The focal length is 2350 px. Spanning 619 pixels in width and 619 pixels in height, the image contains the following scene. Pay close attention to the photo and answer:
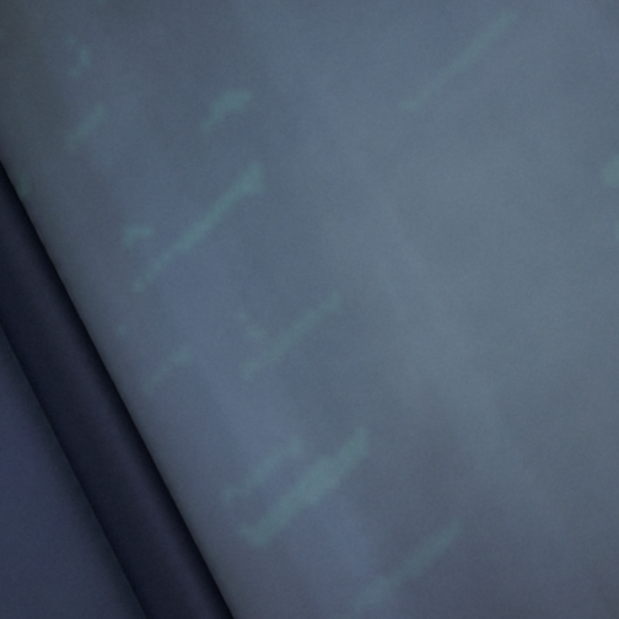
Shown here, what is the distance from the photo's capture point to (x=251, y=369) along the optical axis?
0.536 m

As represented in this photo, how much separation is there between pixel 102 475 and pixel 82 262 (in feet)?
0.171

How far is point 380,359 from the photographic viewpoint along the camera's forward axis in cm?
50.8

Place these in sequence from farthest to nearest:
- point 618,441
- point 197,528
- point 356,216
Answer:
point 197,528 > point 356,216 > point 618,441

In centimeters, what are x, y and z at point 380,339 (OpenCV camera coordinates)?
(1.5, 0.6, 50.7)

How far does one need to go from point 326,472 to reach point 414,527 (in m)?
0.027

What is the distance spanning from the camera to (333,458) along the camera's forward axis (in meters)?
0.522

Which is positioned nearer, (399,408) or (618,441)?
(618,441)

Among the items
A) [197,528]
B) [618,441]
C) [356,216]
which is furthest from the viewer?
[197,528]

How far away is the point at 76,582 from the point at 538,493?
0.131m

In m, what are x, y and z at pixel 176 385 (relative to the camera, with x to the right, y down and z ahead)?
(-0.031, 0.018, 0.555)

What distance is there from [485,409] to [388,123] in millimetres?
64

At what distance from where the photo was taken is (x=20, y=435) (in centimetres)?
57.4

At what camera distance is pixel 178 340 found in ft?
1.810

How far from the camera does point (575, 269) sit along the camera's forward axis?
1.531 ft

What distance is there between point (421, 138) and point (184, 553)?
12.7cm

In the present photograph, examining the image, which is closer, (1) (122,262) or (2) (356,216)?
(2) (356,216)

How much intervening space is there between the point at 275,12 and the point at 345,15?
0.021 meters

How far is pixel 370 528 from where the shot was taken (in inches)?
20.39

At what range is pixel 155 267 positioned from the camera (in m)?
0.553

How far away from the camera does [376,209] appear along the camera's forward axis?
501mm

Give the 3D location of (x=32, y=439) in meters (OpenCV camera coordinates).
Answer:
(-0.068, 0.032, 0.576)
